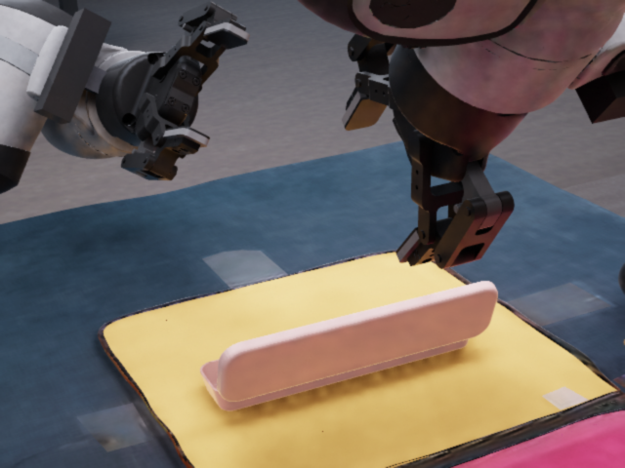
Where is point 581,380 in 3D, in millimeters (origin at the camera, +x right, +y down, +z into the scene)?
(183, 100, 786)

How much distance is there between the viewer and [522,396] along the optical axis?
0.771 meters

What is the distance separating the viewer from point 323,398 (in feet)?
2.569

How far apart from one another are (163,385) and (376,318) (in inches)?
6.52

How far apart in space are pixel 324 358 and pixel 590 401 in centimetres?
17.7

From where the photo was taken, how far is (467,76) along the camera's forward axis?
52.4 centimetres

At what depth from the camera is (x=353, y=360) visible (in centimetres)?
77.2

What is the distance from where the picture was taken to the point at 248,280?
0.971m

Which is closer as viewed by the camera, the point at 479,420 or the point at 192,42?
the point at 479,420

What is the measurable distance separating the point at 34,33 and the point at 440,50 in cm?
55.6

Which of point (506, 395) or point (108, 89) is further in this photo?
point (108, 89)

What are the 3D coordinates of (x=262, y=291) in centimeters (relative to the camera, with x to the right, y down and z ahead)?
(-4.1, 4.7, 94.3)

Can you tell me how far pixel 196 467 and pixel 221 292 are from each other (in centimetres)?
24.9

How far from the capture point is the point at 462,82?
0.529 metres

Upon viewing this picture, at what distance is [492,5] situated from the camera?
436 millimetres

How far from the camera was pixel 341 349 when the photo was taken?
759 mm

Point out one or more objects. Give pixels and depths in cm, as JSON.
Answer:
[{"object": "pink case", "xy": [365, 343], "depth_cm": 76.6}]
